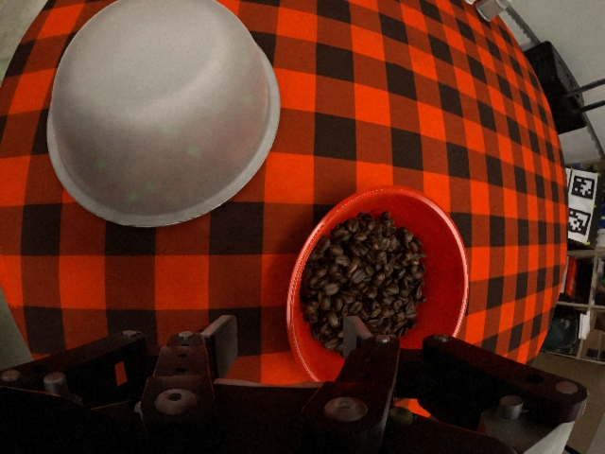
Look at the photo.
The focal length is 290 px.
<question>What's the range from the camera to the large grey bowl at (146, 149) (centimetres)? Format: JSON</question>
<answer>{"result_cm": 13.5}</answer>
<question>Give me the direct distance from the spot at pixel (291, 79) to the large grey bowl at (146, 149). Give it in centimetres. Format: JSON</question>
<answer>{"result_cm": 15.1}</answer>
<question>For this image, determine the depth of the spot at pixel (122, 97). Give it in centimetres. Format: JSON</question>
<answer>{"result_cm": 11.9}</answer>
